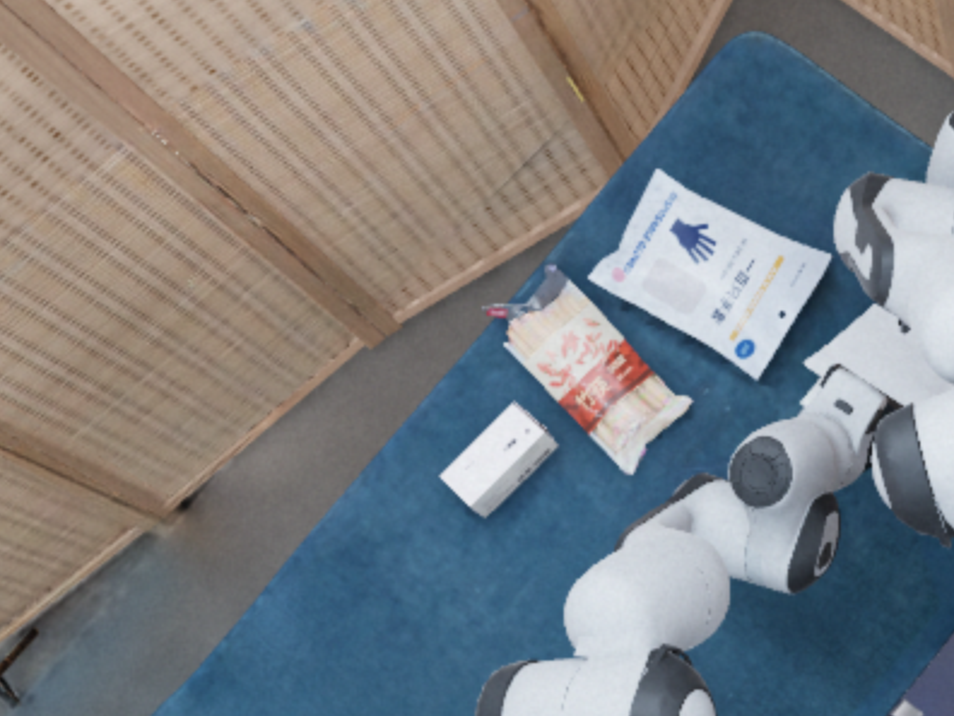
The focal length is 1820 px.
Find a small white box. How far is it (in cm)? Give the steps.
Position in the image: (478, 464)
Opposite edges: (460, 498), (537, 421)
Span in pixels = √((537 − 460)² + (498 − 421)²) = 109 px
Physical span ≈ 13.1 cm
Depth = focal length × physical span / span in pixels = 1820 × 13.1 / 109 = 218.7 cm
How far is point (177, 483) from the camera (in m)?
3.114
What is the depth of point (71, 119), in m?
2.266
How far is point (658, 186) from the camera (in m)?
2.263
